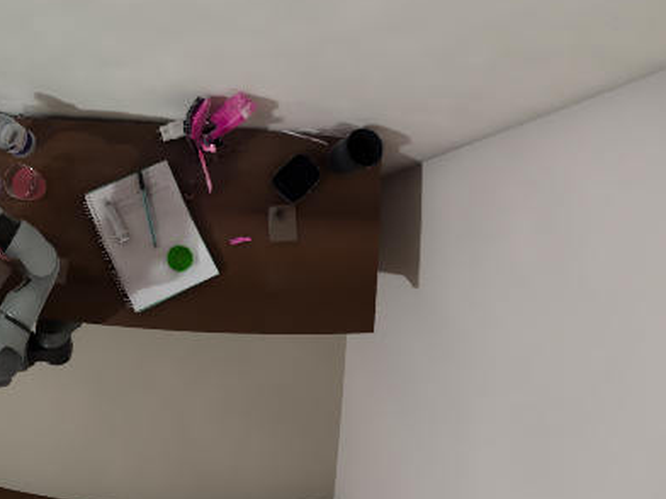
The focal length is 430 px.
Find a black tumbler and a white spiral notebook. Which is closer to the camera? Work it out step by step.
Black tumbler: pixel (359, 145), depth ≈ 100.5 cm
White spiral notebook: pixel (170, 221), depth ≈ 90.9 cm
Comparison: 90.9 < 100.5
Answer: white spiral notebook
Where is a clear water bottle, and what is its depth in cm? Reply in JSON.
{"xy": [14, 134], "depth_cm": 73.0}
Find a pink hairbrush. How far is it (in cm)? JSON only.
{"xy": [242, 109], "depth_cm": 75.4}
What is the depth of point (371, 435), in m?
1.425
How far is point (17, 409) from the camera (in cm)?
138.0
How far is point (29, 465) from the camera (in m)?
1.354
